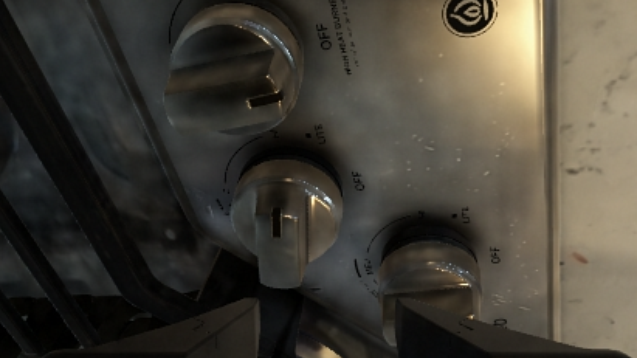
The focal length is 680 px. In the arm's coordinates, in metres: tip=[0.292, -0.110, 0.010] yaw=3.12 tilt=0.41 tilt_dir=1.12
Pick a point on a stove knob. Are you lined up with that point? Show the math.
Stove knob: pixel (245, 75)
Spot straight below the gripper: (361, 140)
Gap right in the image ≈ -0.032 m
Gap up in the image ≈ 0.046 m
Image right, in the arm's axes = (cos(yaw), sin(yaw)) = (cos(3.12), sin(3.12)) = (-1.000, 0.022)
Image up, in the arm's axes = (-sin(yaw), cos(yaw)) = (-0.022, -1.000)
Move = gap right · image right + gap up · image up = -0.032 · (-1.000, 0.022) + 0.046 · (-0.022, -1.000) = (0.031, -0.047) m
Goal = tip + move = (0.292, -0.110) + (0.031, -0.047) = (0.323, -0.157) m
Distance to move = √(0.031² + (-0.047)²) = 0.056 m
Lined up (within 0.02 m)? 0.056 ≥ 0.02, so no
